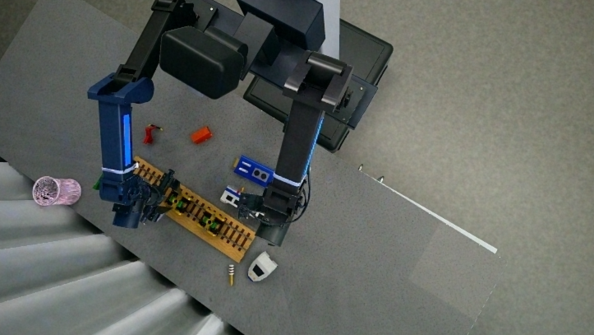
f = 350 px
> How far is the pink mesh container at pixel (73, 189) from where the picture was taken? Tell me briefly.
Depth: 45.2 inches.
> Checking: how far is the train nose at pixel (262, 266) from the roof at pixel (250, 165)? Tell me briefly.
Roughly 12.1 inches in a straight line.
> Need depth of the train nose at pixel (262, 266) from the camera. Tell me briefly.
Close to 40.7 inches.
